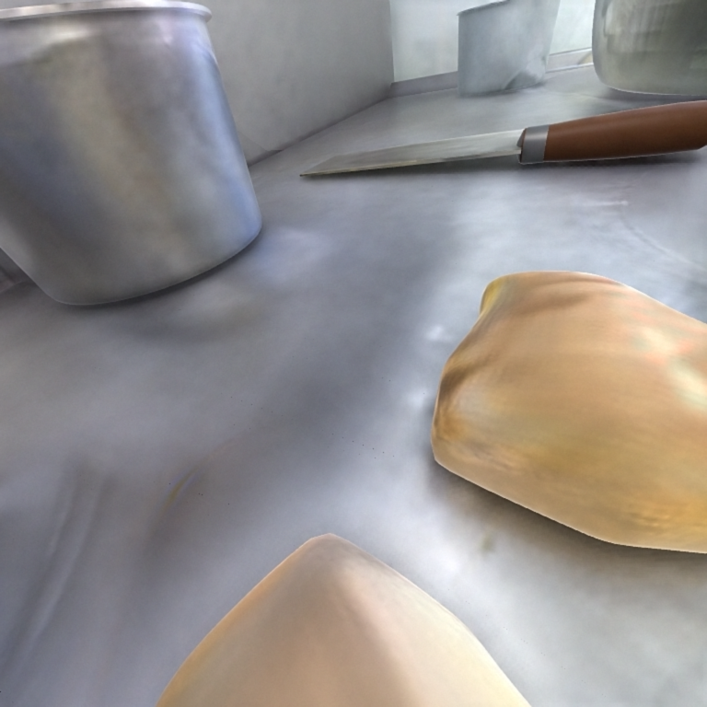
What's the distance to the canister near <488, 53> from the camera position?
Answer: 20.0 inches
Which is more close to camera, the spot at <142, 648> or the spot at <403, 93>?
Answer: The spot at <142, 648>
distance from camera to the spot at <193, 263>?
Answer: 7.0 inches
